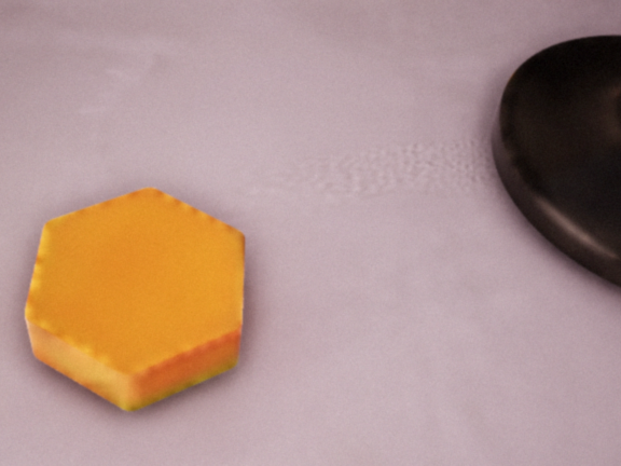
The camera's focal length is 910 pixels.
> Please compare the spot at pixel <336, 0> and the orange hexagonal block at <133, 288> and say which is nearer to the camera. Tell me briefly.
The orange hexagonal block at <133, 288> is closer to the camera.
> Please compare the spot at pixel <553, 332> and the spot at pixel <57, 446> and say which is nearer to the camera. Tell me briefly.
The spot at pixel <57, 446> is closer to the camera.
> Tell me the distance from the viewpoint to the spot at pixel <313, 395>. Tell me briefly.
Its depth is about 0.203 meters.
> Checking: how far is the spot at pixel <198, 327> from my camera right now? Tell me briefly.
0.192 meters.
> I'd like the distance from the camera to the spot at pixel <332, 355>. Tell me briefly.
It's about 0.210 meters away.
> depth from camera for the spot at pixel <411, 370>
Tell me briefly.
It's 0.210 meters away.
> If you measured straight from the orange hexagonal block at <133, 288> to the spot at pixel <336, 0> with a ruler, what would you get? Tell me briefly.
Straight line: 0.144 meters.
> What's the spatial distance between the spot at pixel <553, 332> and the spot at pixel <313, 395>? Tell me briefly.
Roughly 0.062 meters in a straight line.
